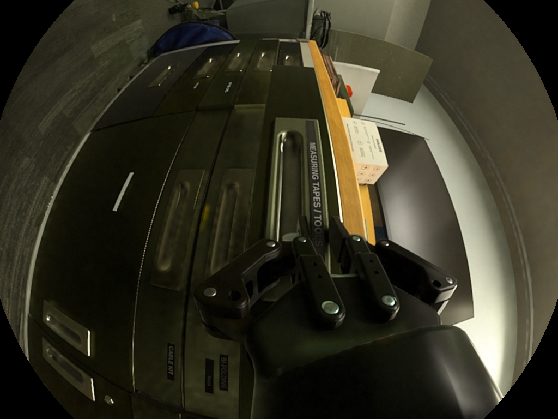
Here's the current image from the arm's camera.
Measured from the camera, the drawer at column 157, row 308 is 0.228 metres away.
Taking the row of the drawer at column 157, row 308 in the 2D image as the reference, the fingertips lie above it.
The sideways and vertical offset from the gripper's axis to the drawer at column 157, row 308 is 0.204 metres to the left and 0.142 metres down.
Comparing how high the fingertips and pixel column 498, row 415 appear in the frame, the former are higher.
